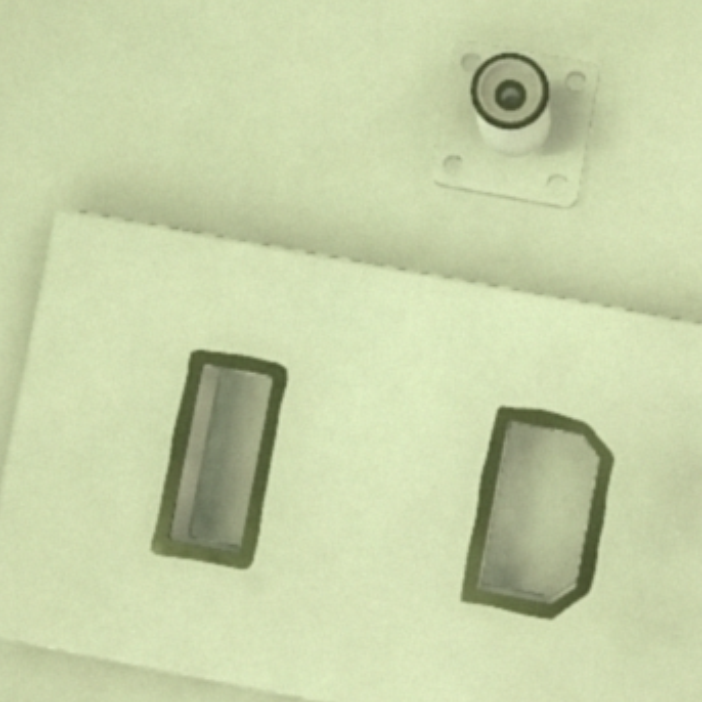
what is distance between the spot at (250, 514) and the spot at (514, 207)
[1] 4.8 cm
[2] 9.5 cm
[1]
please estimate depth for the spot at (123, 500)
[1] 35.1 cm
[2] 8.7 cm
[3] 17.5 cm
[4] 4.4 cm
[3]
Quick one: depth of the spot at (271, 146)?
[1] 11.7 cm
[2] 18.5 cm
[2]
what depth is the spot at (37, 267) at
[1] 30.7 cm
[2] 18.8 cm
[2]
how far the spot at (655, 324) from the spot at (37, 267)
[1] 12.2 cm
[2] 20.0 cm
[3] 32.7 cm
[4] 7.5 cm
[4]
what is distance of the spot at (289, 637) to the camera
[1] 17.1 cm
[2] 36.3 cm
[1]
